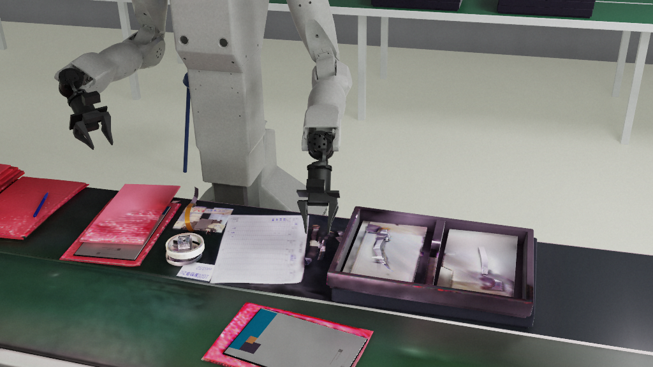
(1) What's the camera's distance to the paper sheet @ (240, 246)? Reply in plain English.
Solution: The paper sheet @ (240, 246) appears at a camera distance of 1.81m.
(2) how much farther is the spot at (307, 17) compared to the spot at (448, 362)
Reply in plain English.
Solution: From the camera, the spot at (307, 17) is more distant than the spot at (448, 362) by 0.64m.
(3) What's the z-distance of the flat red rectangle @ (146, 249) from the camera? Reply in plain English.
Solution: The flat red rectangle @ (146, 249) lies at roughly 1.81m from the camera.
(4) What is the Euclidean distance between the paper sheet @ (240, 246) and the flat red rectangle @ (146, 249)? Reply in plain English.
Solution: The Euclidean distance from the paper sheet @ (240, 246) to the flat red rectangle @ (146, 249) measures 0.23m.
(5) which one closer to camera, the spot at (467, 282) or the spot at (225, 151)? Reply in plain English.
Solution: Of the spot at (467, 282) and the spot at (225, 151), the one in front from the camera's view is the spot at (467, 282).
(6) Tell which is farther away: the spot at (259, 255) or the spot at (68, 182). Reply in plain English.
Solution: Seen from the camera, of the spot at (259, 255) and the spot at (68, 182) the further one is the spot at (68, 182).
